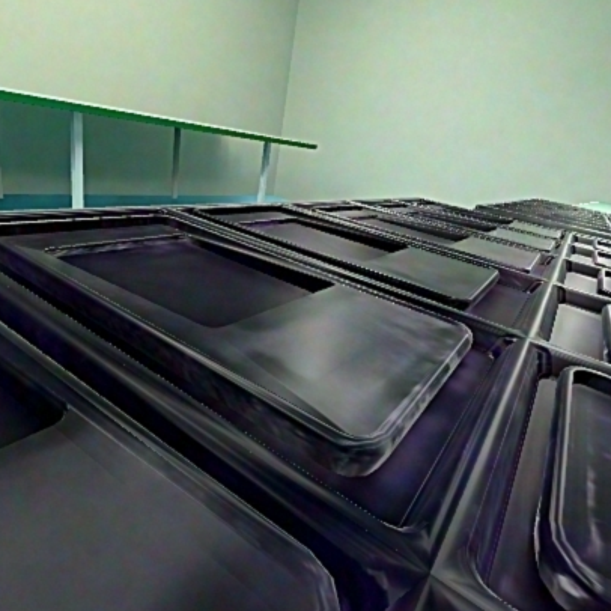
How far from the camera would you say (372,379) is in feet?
0.215

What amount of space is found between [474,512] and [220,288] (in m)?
0.079

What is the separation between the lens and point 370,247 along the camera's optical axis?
175 millimetres

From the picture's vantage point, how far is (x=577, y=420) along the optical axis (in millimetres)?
68

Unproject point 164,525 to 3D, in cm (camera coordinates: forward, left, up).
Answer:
(3.9, 1.2, -1.9)

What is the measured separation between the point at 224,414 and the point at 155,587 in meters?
0.028

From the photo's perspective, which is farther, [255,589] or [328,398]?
[328,398]

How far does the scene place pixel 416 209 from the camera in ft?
0.985

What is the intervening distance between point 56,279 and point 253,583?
0.235 feet

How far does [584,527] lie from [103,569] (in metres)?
0.051

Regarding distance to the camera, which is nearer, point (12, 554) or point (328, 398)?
point (12, 554)

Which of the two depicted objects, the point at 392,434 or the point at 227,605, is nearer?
the point at 227,605

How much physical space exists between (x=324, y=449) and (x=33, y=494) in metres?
0.030

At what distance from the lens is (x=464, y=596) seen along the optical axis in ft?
0.117

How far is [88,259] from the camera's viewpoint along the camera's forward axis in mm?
111

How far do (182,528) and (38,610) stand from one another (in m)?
0.011

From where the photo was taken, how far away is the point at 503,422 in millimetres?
59

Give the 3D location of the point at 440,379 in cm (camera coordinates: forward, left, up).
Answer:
(6.9, -2.4, -1.2)

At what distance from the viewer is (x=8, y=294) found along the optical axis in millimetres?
74

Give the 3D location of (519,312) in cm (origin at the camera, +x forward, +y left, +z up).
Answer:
(12.4, -6.9, -0.2)

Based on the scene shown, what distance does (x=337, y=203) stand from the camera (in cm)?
25.3
